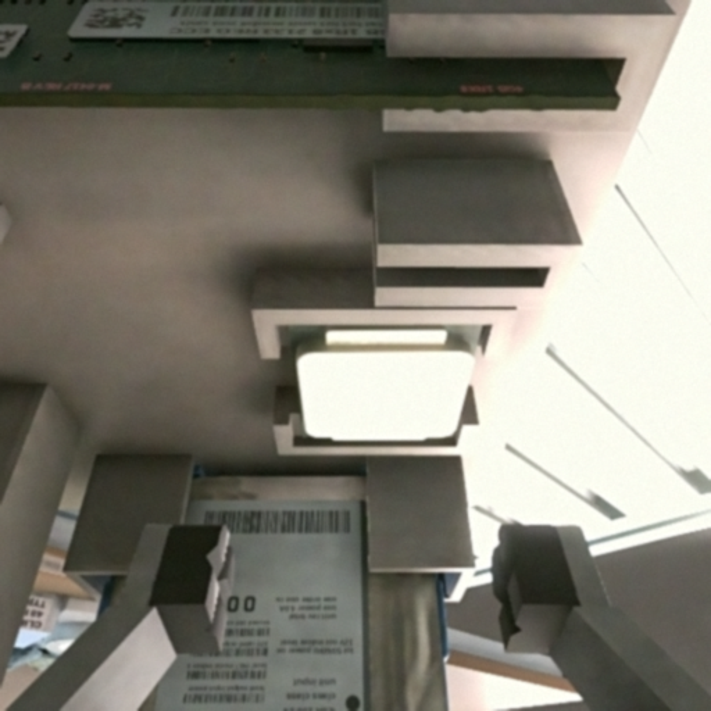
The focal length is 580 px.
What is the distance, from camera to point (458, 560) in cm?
18.3

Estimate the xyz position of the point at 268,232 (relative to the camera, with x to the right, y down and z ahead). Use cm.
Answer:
(-1.9, -2.7, 12.8)

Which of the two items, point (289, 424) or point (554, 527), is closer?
point (554, 527)

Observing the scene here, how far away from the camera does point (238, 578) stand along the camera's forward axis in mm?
187

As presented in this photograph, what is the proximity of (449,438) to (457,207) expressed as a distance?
0.089 metres

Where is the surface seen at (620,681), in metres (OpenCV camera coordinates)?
(0.041, 0.050, 0.090)

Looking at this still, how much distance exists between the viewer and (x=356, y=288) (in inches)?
5.19

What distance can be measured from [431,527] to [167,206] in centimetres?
12.7

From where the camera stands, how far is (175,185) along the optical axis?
0.387ft

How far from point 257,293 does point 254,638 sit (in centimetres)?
10.9

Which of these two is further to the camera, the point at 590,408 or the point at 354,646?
the point at 590,408

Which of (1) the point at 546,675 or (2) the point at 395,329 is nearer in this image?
(2) the point at 395,329

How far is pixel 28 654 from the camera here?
755 mm

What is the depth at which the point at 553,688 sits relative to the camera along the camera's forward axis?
1096 mm

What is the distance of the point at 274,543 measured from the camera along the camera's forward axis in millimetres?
193

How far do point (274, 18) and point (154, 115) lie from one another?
1.36 inches

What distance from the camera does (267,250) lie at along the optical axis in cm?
13.2
